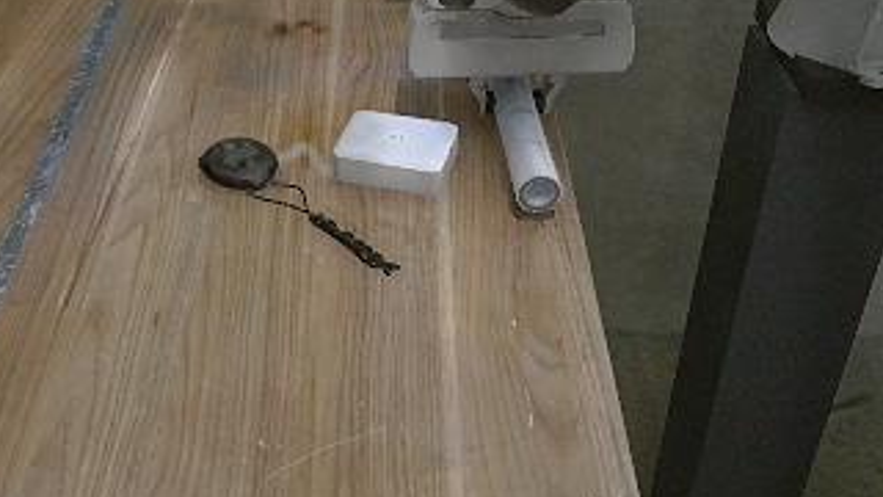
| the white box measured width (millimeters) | 104 |
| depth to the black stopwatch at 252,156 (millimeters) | 945 |
